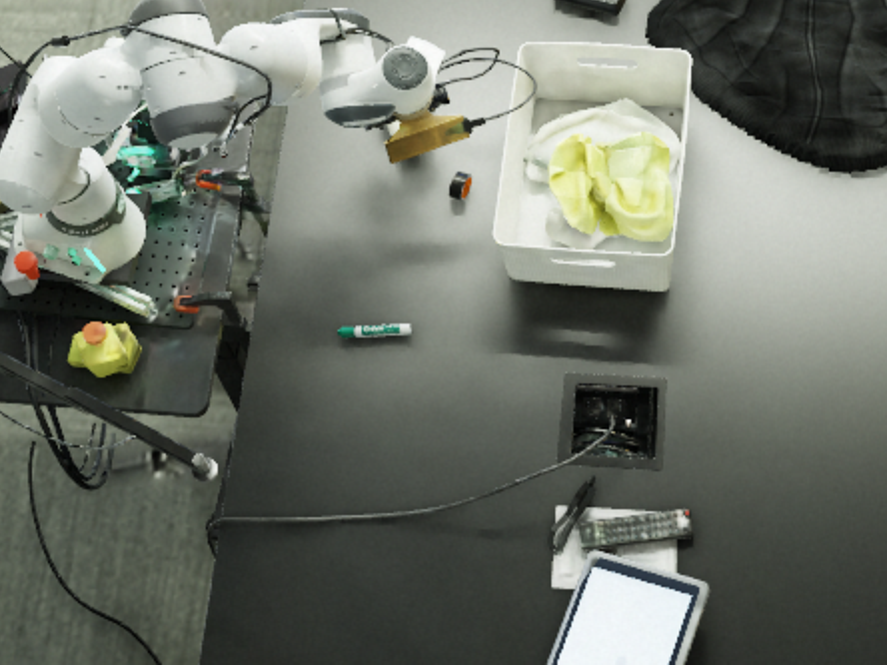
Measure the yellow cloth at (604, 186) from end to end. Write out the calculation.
Actual span ≈ 20.1 cm
Edge pixels: (549, 186), (670, 186)
Span in the image = 670 - 549 = 121 px
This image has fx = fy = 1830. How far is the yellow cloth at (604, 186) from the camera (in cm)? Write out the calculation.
Distance from the camera = focal length · actual span / span in the image = 1830 · 20.1 / 121 = 304.0 cm
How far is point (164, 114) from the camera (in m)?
2.472
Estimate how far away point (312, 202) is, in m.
3.154
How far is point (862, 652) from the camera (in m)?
2.728
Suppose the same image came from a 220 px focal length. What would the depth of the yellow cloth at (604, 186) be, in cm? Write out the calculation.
Distance from the camera = focal length · actual span / span in the image = 220 · 20.1 / 121 = 36.5 cm
